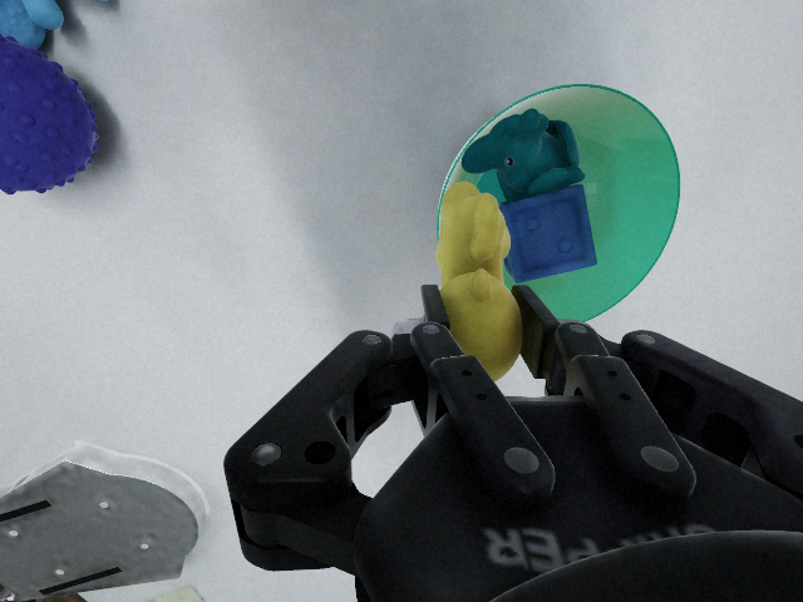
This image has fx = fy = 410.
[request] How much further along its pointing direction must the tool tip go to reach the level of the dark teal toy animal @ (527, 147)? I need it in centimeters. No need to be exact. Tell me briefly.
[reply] That'd be 10 centimetres.
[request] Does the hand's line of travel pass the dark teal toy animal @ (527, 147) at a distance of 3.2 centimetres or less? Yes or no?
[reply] No.
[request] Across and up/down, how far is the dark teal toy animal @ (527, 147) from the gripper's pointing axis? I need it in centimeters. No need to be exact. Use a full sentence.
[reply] The gripper should go 5 centimetres to the right and 6 centimetres up.
